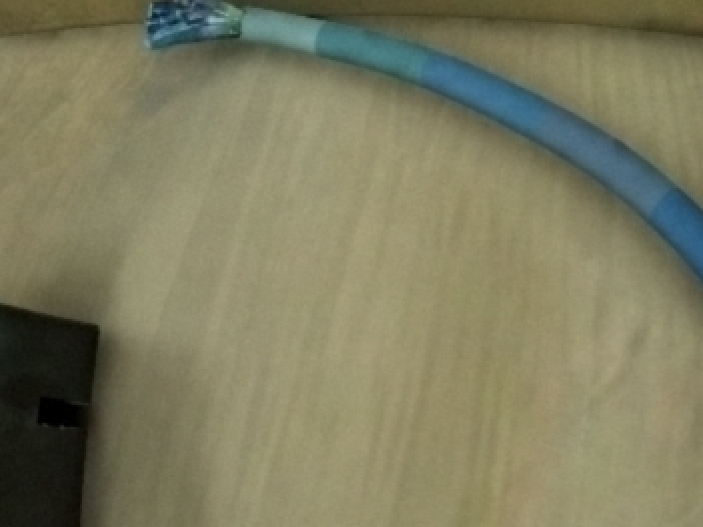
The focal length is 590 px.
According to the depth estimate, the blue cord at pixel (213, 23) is 19 centimeters from the camera.
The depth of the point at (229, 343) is 15 centimeters.
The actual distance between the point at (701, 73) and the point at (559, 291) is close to 9 centimeters.
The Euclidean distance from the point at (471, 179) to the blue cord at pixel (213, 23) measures 11 centimeters.
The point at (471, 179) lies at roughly 16 centimeters from the camera.
